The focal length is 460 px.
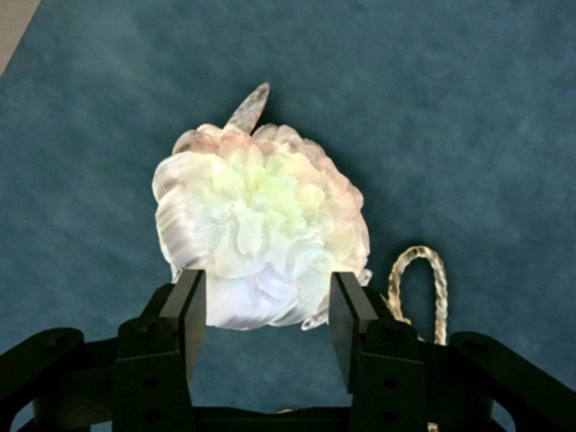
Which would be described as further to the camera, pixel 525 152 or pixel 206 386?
pixel 206 386

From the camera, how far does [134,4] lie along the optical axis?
24.7 centimetres

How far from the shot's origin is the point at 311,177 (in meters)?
0.212

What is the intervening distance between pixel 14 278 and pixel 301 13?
23.3cm

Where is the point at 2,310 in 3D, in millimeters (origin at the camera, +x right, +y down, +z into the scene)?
(-180, 60, 289)

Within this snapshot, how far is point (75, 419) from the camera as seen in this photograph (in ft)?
0.331

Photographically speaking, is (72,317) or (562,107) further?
(72,317)

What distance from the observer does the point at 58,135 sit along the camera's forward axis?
26.3 cm

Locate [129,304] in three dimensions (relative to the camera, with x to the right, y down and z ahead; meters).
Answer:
(-0.101, 0.056, 0.291)

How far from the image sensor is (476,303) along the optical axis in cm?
30.2

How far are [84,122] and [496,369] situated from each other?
0.246 metres

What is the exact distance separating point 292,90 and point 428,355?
188 mm

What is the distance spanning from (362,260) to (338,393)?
122 mm

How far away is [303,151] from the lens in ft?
0.718

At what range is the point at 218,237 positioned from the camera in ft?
0.670

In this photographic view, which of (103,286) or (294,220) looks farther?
(103,286)

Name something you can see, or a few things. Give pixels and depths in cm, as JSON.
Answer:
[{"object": "pearly white ruffled ball", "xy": [300, 208], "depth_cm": 20.7}]

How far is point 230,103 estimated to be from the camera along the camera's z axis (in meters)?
0.263
